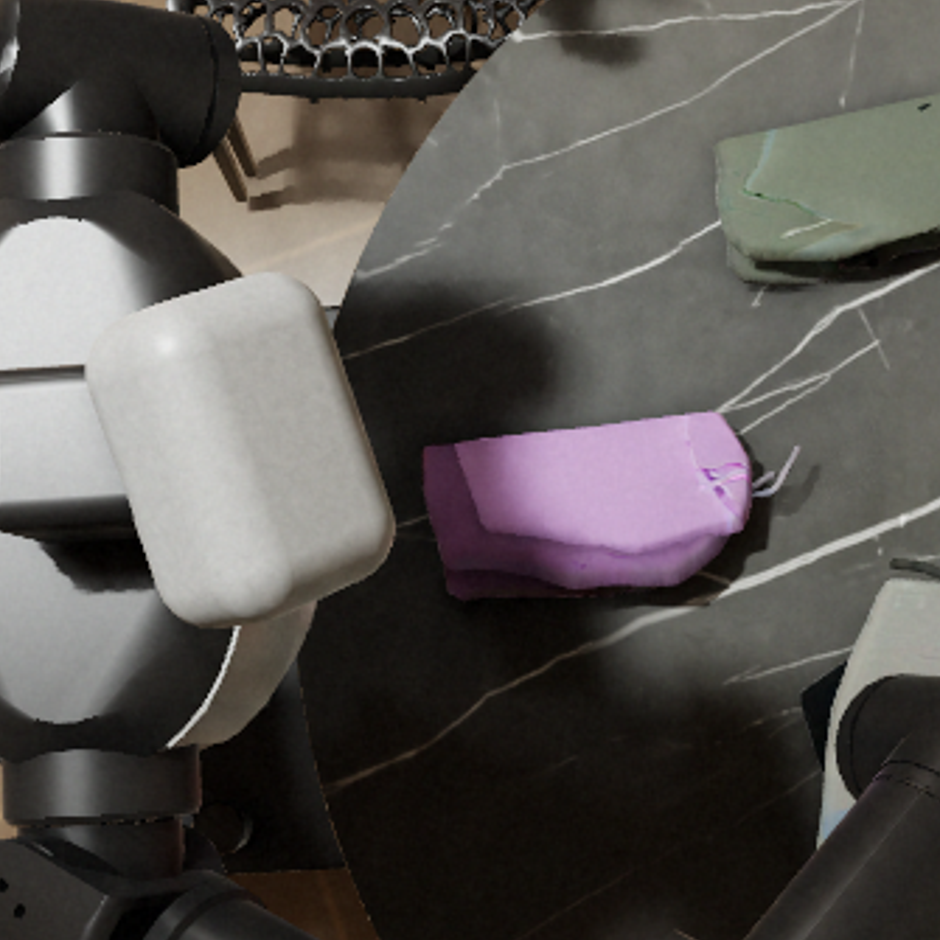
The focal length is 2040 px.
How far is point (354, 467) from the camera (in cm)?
95.5
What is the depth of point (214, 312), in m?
0.922
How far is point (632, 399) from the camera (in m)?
1.637
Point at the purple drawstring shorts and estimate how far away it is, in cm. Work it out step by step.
Pixel: (596, 492)
Edges: (435, 530), (779, 490)
Apparent size = sqrt((779 - 435)**2 + (530 - 490)**2) = 346 px
Real size ~ 26.9 cm
Distance = focal length * real size / apparent size = 2040 * 26.9 / 346 = 158.6 cm
